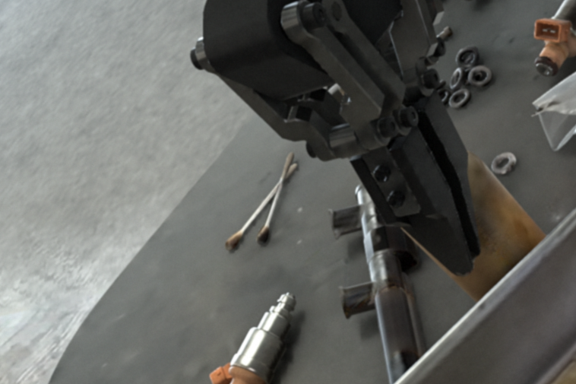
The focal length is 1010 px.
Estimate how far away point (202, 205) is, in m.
0.71
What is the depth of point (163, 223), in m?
0.73
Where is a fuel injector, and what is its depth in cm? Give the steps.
Position in the image: (261, 347)
Endpoints: (244, 340), (275, 369)
Size in pixels = √((275 - 244)² + (369 - 340)²) = 42 px
Physical size ≈ 2.4 cm
Depth = focal length · physical size / size in pixels = 1010 · 2.4 / 42 = 57.7 cm
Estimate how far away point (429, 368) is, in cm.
43.0
